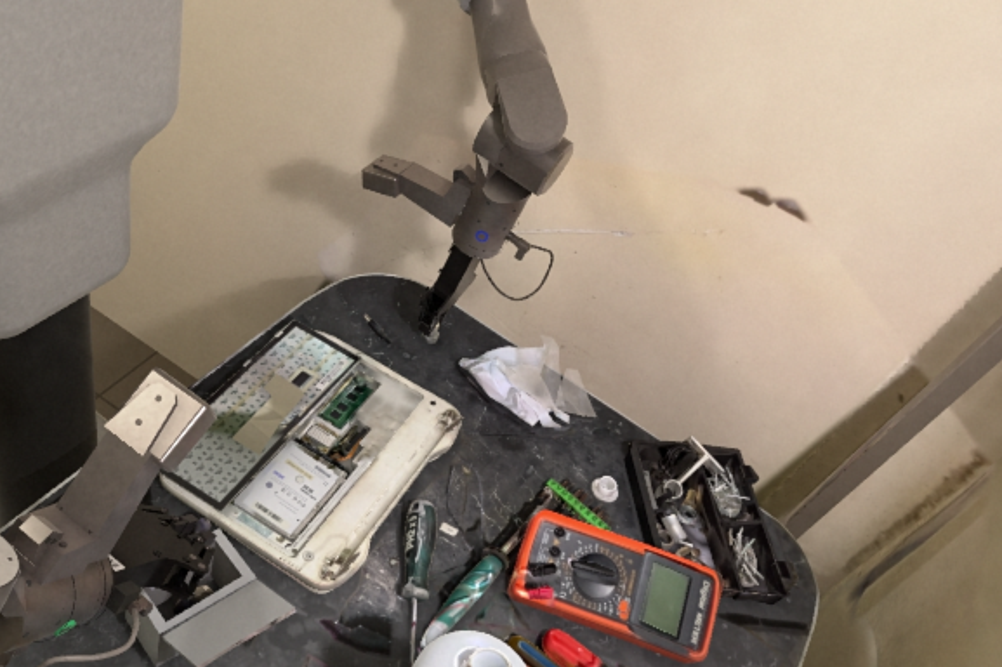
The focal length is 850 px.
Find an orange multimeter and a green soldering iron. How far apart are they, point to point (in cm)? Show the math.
Orange multimeter: pixel (612, 587), depth ≈ 82.4 cm
Green soldering iron: pixel (490, 565), depth ≈ 83.5 cm
Difference across the image ≈ 11.8 cm
Depth difference = 83.5 − 82.4 = 1.1 cm
Straight-line distance = √(difference across the image² + depth difference²) = √(11.8² + 1.1²) = 11.9 cm
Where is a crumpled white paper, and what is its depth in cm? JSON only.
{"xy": [504, 377], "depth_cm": 99.5}
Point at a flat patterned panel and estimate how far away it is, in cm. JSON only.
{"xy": [278, 377], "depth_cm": 90.8}
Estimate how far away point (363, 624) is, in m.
0.793
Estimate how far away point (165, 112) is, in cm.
70.1
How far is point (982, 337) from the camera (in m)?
0.831
